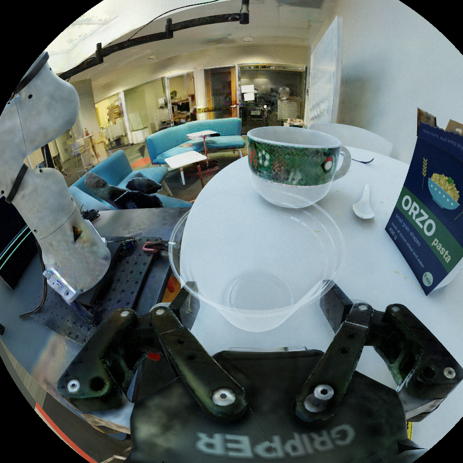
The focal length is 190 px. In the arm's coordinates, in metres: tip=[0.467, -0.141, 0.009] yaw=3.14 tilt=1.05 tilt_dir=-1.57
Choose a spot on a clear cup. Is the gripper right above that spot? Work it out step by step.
Clear cup: pixel (214, 254)
Where the gripper would land: (259, 295)
Error right in the image ~ -0.034 m
Error up in the image ~ 0.018 m
Image right, in the arm's axes = (cos(yaw), sin(yaw)) = (cos(3.14), sin(3.14)) = (-1.000, 0.002)
Image up, in the arm's axes = (-sin(yaw), cos(yaw)) = (-0.002, -1.000)
Move = error right * image right + error up * image up = -0.034 * (-1.000, 0.002) + 0.018 * (-0.002, -1.000) = (0.034, -0.018) m
Goal = tip + move = (0.467, -0.141) + (0.034, -0.018) = (0.501, -0.159) m
Distance to move = sqrt(0.034**2 + (-0.018)**2) = 0.038 m
Lined up (within 0.02 m)? 0.038 >= 0.02, so no
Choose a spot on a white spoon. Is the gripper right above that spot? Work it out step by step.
White spoon: pixel (367, 212)
Where the gripper would land: (259, 295)
Error right in the image ~ 0.156 m
Error up in the image ~ 0.117 m
Image right, in the arm's axes = (cos(yaw), sin(yaw)) = (cos(3.14), sin(3.14)) = (-1.000, 0.002)
Image up, in the arm's axes = (-sin(yaw), cos(yaw)) = (-0.002, -1.000)
Move = error right * image right + error up * image up = 0.156 * (-1.000, 0.002) + 0.117 * (-0.002, -1.000) = (-0.156, -0.117) m
Goal = tip + move = (0.467, -0.141) + (-0.156, -0.117) = (0.311, -0.258) m
Distance to move = sqrt((-0.156)**2 + (-0.117)**2) = 0.195 m
Lined up (within 0.02 m)? 0.195 >= 0.02, so no
